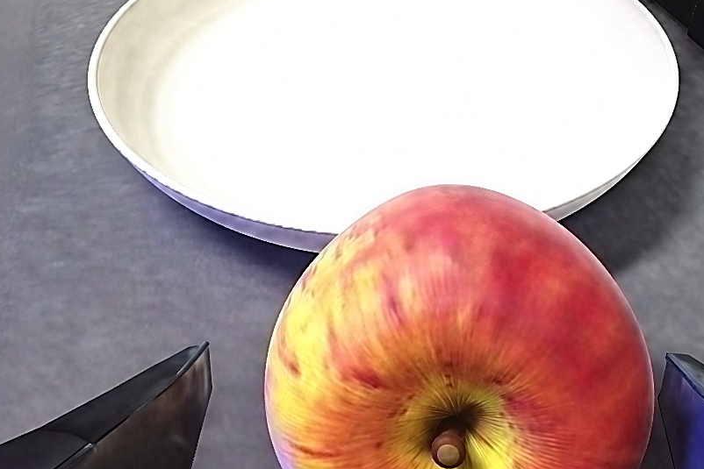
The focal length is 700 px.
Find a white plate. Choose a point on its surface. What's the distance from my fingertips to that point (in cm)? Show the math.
Where the fingertips would meet: pixel (435, 376), depth ≈ 13.8 cm
White plate: pixel (233, 81), depth ≈ 26.5 cm
Forward = object depth - fingertip depth = 26.5 - 13.8 = 12.7 cm
Right of the fingertips ≈ -7.5 cm
Down from the fingertips ≈ -8.8 cm
Straight-line distance = √(forward² + right² + down²) = √(12.7² + (-7.5)² + (-8.8)²) = 17.2 cm
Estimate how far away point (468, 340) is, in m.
0.106
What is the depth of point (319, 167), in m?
0.231
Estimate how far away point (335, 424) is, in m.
0.109
